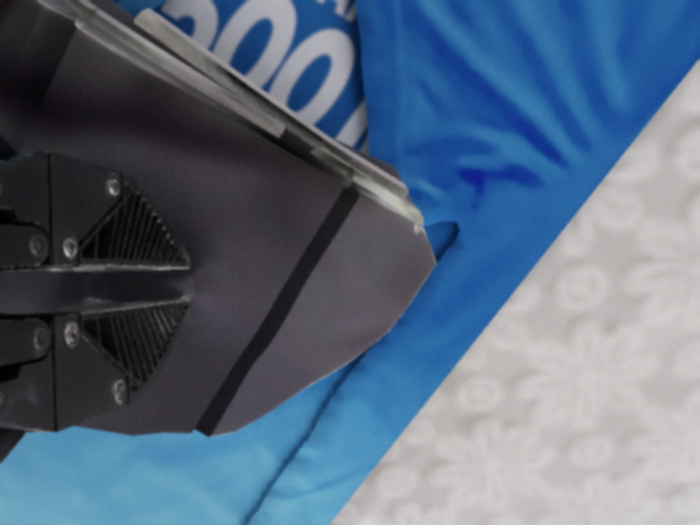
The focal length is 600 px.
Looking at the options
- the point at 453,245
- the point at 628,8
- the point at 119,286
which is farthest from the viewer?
the point at 453,245

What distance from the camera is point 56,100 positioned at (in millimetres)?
192

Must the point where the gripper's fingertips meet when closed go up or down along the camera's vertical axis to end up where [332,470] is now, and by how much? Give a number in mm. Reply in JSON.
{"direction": "down", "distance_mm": 139}

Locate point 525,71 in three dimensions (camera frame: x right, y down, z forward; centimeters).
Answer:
(8.7, -9.4, 29.7)

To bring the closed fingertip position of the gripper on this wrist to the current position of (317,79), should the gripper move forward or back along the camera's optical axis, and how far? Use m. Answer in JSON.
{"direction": "forward", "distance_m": 0.107}

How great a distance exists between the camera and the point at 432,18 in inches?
11.20

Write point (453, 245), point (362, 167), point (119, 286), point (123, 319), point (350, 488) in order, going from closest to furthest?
point (123, 319) → point (119, 286) → point (362, 167) → point (453, 245) → point (350, 488)

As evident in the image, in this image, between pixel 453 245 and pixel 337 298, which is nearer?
pixel 337 298

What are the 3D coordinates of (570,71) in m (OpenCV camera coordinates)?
(0.110, -0.095, 0.297)

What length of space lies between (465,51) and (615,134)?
9.3 centimetres

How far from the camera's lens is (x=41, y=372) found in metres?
0.120

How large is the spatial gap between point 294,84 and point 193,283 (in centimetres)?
14.4

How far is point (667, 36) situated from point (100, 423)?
309 mm

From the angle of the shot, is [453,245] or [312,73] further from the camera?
[453,245]

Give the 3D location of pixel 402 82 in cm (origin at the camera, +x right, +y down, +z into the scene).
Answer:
(2.6, -8.9, 29.8)

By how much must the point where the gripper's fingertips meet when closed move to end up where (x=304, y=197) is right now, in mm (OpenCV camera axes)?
(49, -30, 16)

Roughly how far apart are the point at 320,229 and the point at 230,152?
0.046 meters

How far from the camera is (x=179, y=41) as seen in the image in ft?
0.722

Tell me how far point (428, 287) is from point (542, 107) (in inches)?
4.63

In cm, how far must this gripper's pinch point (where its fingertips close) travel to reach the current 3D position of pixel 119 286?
1.3

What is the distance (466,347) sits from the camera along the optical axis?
0.377m

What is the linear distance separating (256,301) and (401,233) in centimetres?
6.6

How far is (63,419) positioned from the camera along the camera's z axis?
12.6 centimetres

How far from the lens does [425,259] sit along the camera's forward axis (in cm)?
26.7

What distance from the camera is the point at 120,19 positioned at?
215 millimetres

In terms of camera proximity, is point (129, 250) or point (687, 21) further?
point (687, 21)

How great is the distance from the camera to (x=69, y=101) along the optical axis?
19.2cm
